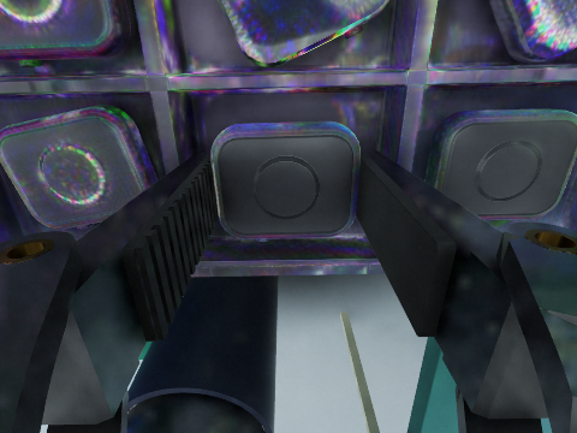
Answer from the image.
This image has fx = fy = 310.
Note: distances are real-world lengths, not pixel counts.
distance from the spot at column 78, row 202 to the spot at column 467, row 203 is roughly 14.0 centimeters
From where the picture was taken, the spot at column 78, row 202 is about 11.1 centimeters away.
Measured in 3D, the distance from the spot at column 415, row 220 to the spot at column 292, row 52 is 6.4 centimeters.
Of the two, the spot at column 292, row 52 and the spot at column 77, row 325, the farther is the spot at column 292, row 52.
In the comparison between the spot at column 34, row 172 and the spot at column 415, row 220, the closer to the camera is the spot at column 415, row 220.
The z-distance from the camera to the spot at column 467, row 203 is 11.4 centimeters.
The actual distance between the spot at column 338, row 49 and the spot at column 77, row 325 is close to 10.3 centimeters.
